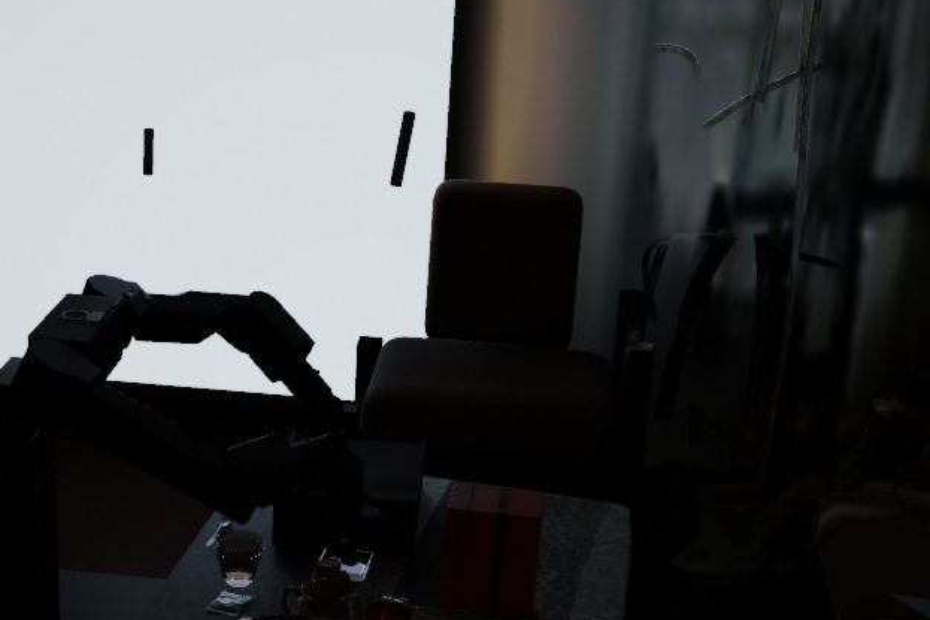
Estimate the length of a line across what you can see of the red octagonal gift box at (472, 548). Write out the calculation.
Physical size ≈ 8.5 cm
Opposite edges: (443, 545), (492, 551)
Size in pixels = √((492 − 443)² + (551 − 545)²) = 49 px
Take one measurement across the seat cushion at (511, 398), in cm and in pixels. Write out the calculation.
Physical size ≈ 58.8 cm
Opposite edges: (368, 387), (613, 406)
Size in pixels = √((613 − 368)² + (406 − 387)²) = 246 px
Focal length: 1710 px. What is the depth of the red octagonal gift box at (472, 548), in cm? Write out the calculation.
Distance = focal length × physical size / size in pixels = 1710 × 8.5 / 49 = 296.6 cm
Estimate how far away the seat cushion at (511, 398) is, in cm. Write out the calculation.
Distance = focal length × physical size / size in pixels = 1710 × 58.8 / 246 = 408.7 cm
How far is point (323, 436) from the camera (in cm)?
312.7
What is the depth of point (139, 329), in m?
3.336
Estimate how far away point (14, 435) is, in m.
3.139
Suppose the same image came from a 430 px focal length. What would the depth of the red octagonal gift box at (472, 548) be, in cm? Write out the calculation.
Distance = focal length × physical size / size in pixels = 430 × 8.5 / 49 = 74.6 cm
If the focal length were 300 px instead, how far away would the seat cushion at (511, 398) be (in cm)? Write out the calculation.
Distance = focal length × physical size / size in pixels = 300 × 58.8 / 246 = 71.7 cm
